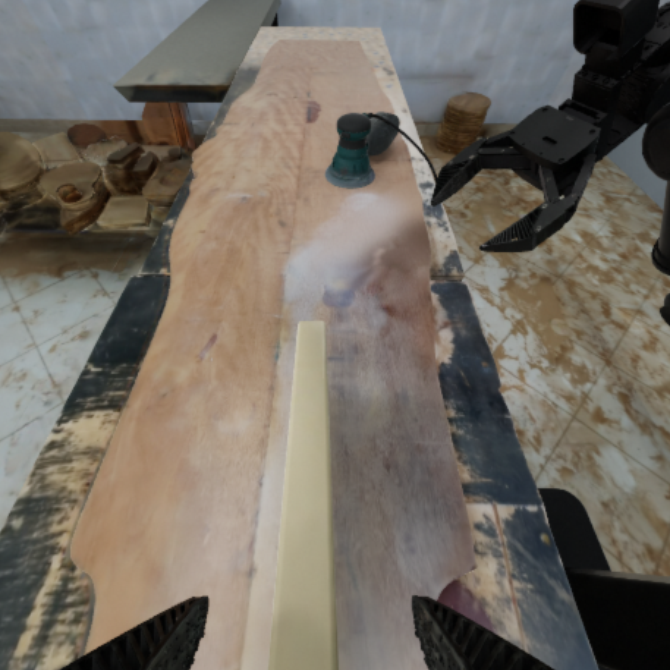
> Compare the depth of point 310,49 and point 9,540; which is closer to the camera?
Point 9,540.
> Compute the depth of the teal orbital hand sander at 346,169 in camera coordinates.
~703 millimeters.
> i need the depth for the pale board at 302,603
~112 millimeters.
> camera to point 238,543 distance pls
~336 millimeters.
